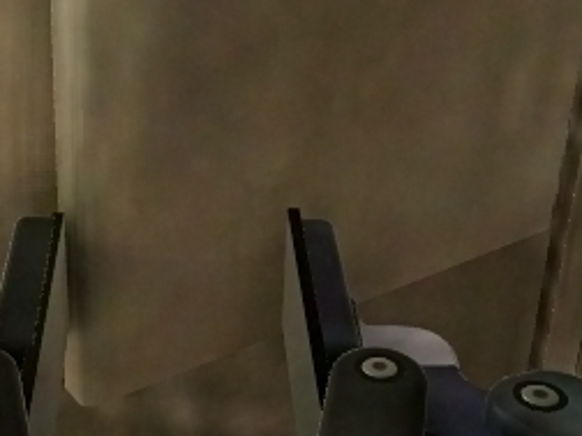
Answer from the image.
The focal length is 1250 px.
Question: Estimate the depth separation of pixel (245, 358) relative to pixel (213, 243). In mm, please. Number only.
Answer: 177

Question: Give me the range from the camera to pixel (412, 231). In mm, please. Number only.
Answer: 239

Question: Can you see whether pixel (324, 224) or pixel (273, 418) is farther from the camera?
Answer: pixel (273, 418)

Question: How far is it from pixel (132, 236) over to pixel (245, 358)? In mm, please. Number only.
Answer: 194

